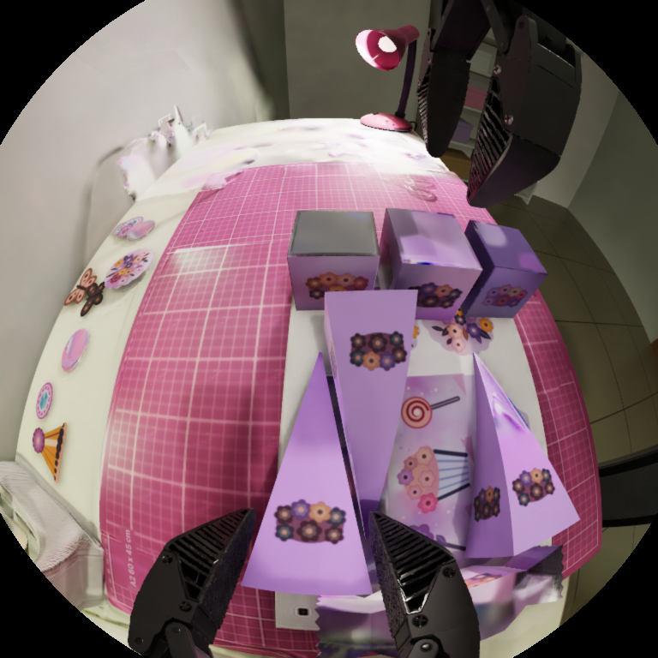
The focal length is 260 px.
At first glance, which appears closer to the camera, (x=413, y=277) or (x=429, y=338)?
(x=413, y=277)

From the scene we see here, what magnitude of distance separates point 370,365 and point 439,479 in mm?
94

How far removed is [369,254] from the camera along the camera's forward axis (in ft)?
0.53

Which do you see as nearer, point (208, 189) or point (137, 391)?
point (137, 391)

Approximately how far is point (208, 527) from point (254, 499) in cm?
5.7

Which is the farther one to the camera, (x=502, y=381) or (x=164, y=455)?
(x=502, y=381)

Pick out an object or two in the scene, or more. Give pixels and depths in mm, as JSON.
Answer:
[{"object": "paper cube", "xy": [341, 243], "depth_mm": 167}, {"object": "paper pyramid", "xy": [308, 487], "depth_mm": 111}]

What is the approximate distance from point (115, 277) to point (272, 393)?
0.814 feet

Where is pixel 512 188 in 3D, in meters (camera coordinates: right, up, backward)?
(0.081, 0.062, -0.083)

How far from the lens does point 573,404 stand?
0.16 m

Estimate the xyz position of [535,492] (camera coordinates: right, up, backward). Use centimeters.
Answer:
(11.7, -9.3, -9.3)

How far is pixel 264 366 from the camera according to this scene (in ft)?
0.62

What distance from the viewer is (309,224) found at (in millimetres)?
179

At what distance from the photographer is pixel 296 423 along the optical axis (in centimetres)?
14.1

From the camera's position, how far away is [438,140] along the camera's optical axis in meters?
0.14

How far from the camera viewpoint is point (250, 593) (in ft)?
0.33

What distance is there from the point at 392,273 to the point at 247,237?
6.93 inches

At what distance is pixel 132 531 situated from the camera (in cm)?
11.2
